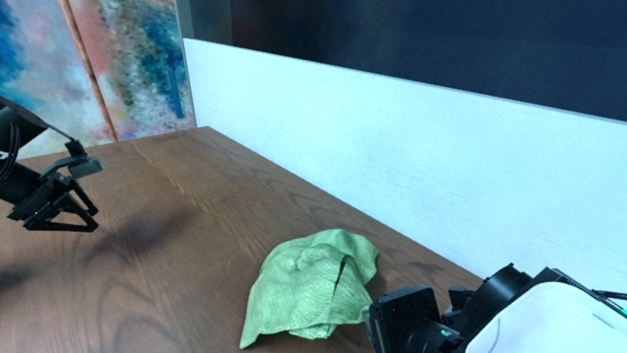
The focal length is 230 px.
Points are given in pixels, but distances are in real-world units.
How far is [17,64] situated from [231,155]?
741 millimetres

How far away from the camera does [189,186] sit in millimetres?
713

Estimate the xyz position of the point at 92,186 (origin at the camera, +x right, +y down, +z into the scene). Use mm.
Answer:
(-645, 29, 660)

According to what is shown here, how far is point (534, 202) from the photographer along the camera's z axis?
43.6 cm

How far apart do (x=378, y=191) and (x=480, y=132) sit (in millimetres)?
278

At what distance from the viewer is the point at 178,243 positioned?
0.52 metres

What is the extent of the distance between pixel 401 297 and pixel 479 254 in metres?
0.42

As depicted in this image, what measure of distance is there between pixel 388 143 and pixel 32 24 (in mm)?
1211

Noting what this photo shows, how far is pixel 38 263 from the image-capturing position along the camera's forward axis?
440mm

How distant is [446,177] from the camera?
0.52 metres

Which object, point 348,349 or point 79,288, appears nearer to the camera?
point 348,349

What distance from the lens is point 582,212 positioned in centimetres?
39.8

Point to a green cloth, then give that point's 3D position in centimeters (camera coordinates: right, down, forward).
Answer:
(307, 267), at (-1.0, 15.1, 37.5)

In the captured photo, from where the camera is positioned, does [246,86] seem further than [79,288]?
Yes

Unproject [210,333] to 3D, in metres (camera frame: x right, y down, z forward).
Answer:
(-0.170, 0.260, 0.371)

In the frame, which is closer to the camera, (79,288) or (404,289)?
(404,289)

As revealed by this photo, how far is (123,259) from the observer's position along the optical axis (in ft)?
1.54

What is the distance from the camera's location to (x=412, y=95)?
0.52 m
